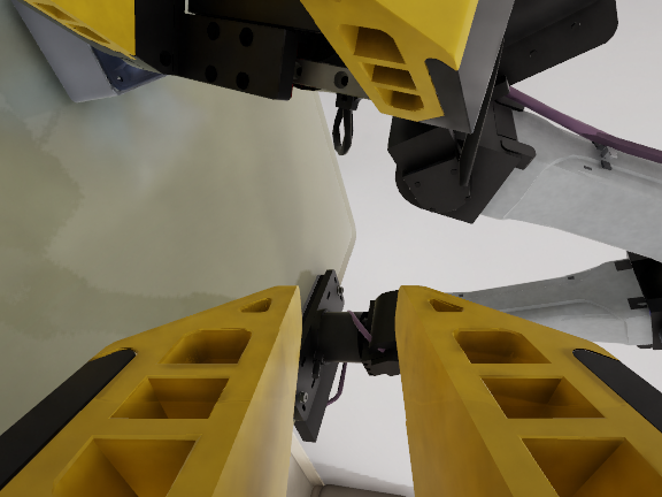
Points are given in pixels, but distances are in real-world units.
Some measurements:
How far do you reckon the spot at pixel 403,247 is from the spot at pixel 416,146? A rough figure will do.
84 centimetres
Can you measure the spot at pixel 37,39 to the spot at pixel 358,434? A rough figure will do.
183 centimetres
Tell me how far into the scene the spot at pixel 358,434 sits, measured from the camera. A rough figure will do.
175 centimetres
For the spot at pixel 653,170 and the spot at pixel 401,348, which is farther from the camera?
the spot at pixel 653,170
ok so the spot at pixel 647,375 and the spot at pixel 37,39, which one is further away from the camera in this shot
the spot at pixel 647,375
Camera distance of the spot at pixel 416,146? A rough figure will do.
21 centimetres
